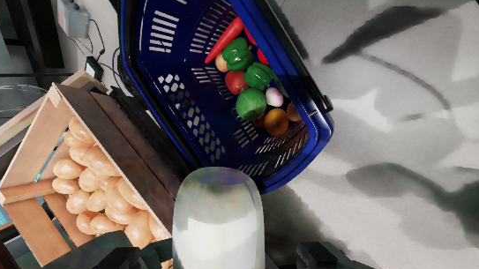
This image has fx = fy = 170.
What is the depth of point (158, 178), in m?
0.358
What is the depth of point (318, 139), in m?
0.240
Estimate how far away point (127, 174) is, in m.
0.307
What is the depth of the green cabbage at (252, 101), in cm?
52.0
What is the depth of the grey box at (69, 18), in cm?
99.8
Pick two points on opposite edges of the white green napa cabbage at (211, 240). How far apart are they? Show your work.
Actual size ≈ 6.1 cm
Endpoints: (172, 240), (264, 240)
Size in pixels = 264 - 172 = 92 px
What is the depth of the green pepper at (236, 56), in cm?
49.9
